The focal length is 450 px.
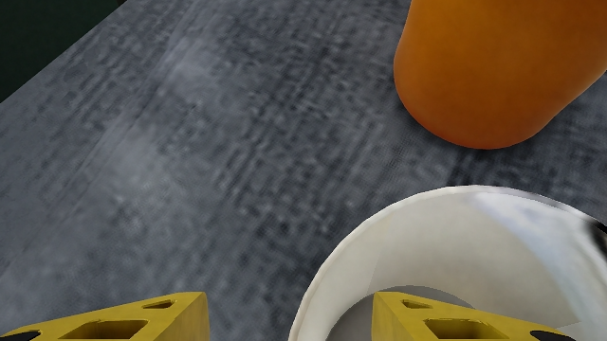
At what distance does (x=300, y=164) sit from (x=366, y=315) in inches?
3.12

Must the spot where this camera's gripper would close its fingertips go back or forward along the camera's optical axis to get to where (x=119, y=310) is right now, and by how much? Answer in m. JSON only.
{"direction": "back", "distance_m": 0.019}

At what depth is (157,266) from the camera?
20.0cm

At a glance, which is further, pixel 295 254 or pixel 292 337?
pixel 295 254

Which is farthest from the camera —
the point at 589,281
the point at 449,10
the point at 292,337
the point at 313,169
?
the point at 313,169

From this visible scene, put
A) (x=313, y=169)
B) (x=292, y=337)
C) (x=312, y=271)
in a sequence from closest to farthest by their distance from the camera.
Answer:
(x=292, y=337) < (x=312, y=271) < (x=313, y=169)

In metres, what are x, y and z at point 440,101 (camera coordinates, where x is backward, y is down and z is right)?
(-0.208, -0.032, 0.064)

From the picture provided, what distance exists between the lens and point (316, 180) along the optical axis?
22.2 cm

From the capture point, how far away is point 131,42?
254 mm

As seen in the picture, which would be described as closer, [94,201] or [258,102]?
[94,201]

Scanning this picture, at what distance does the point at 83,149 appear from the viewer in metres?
0.223

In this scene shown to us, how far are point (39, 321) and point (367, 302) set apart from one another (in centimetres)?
14.0

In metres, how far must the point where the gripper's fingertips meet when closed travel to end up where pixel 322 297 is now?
0.027

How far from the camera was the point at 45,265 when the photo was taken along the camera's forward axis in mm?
198

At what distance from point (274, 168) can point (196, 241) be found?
5.2cm

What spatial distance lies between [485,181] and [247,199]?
0.120 m

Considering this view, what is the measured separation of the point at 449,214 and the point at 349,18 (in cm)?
16.8

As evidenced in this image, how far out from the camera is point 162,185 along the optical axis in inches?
8.54

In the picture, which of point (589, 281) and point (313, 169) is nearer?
point (589, 281)

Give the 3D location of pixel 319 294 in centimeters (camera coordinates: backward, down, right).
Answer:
(-12.0, 3.3, 0.4)

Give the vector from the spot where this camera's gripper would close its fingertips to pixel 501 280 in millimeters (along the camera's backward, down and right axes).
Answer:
(-65, 8, 78)

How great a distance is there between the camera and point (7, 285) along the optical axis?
19.4cm

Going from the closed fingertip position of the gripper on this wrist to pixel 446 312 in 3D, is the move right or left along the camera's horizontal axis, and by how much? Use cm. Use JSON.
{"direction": "right", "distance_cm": 3.0}

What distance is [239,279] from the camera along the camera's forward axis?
19.9cm

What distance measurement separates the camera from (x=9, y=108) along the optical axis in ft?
0.760

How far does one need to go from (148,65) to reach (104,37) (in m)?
0.033

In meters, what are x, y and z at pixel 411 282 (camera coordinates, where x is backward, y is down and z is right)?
(-0.193, 0.049, 0.047)
